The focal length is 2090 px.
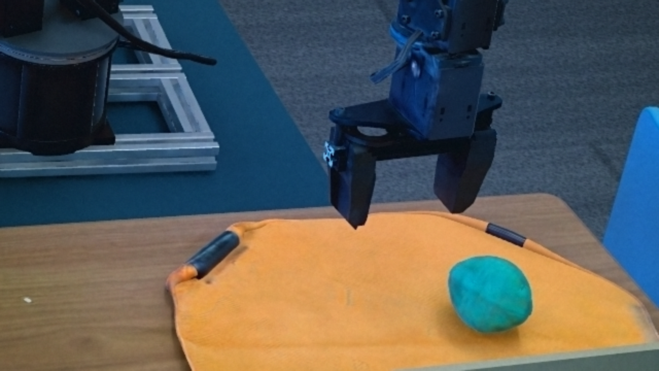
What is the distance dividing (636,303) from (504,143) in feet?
5.412

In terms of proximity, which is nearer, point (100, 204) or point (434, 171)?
point (100, 204)

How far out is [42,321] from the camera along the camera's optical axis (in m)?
1.226

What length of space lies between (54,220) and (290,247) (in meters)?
0.167

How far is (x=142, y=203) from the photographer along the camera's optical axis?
1.415 meters

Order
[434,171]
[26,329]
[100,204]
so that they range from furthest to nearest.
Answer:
[434,171] → [100,204] → [26,329]

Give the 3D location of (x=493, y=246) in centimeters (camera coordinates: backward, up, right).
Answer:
(-136.7, -4.0, 10.7)

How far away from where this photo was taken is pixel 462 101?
106.4cm

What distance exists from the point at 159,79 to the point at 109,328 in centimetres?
32.4

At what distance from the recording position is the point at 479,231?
137.9 centimetres

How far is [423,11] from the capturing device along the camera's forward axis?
1.047 meters

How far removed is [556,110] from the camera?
10.118 ft

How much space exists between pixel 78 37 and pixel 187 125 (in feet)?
0.406

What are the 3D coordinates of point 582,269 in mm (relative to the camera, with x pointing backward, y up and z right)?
(-1361, -55, 164)

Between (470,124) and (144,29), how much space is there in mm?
542

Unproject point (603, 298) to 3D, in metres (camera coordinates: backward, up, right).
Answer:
(-1.339, -0.072, 0.176)

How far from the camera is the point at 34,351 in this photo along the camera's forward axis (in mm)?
1201

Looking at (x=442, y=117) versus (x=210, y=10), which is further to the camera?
(x=210, y=10)

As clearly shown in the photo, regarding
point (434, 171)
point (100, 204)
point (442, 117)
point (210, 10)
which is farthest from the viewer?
point (434, 171)

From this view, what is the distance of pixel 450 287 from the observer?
4.196 feet

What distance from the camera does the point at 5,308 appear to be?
1.230 metres

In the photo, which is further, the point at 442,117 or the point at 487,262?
the point at 487,262

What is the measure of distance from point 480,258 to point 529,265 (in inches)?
3.47
